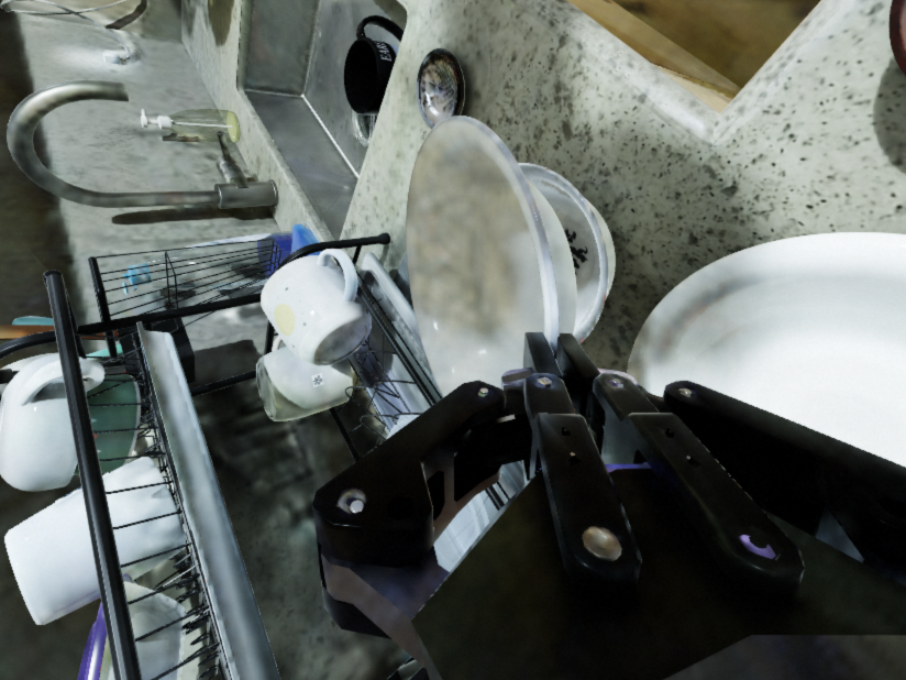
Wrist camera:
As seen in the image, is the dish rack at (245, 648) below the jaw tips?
Yes.
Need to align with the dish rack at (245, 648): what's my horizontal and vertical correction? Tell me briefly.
Move 17.4 cm to the left and 23.2 cm down.
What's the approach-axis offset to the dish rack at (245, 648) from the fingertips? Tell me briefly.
Looks like 4.1 cm.
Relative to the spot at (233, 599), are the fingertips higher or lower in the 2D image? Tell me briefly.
The fingertips are higher in the 2D image.
